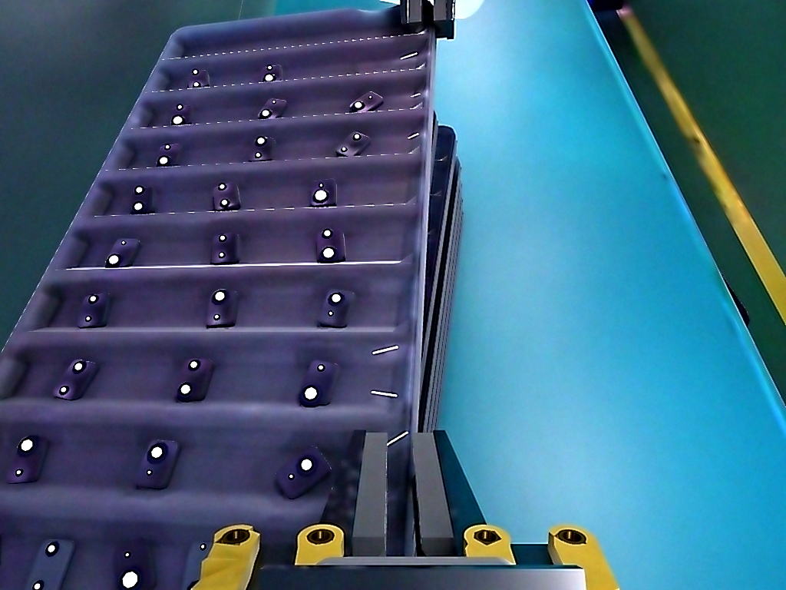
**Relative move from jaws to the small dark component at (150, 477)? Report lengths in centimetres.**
9.4 centimetres to the left, 1.1 centimetres down and 1.2 centimetres forward to reach the small dark component at (150, 477).

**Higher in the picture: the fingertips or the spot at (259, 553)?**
The fingertips are higher in the picture.

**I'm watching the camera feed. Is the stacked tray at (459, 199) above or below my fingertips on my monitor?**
In the picture, the stacked tray at (459, 199) is above the fingertips.

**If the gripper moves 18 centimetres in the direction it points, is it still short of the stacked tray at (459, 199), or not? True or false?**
true

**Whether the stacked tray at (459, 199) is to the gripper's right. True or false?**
true

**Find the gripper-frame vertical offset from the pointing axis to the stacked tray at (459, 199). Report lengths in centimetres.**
Approximately 10.6 centimetres up.

